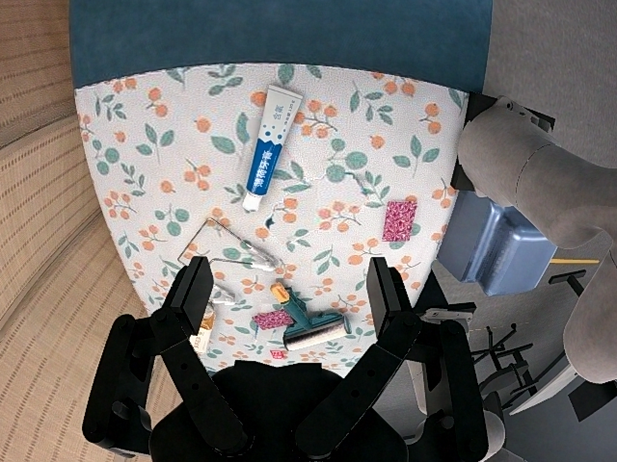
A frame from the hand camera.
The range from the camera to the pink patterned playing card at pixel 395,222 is 0.48 metres.
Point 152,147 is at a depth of 0.39 metres.
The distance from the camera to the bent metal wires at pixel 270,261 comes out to 0.52 metres.
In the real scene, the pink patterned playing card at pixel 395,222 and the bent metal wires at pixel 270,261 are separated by 0.25 metres, point to point.
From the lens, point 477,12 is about 0.27 metres away.
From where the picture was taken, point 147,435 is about 0.06 metres away.
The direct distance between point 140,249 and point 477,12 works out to 0.77 metres.
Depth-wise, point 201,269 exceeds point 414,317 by 0.03 metres.
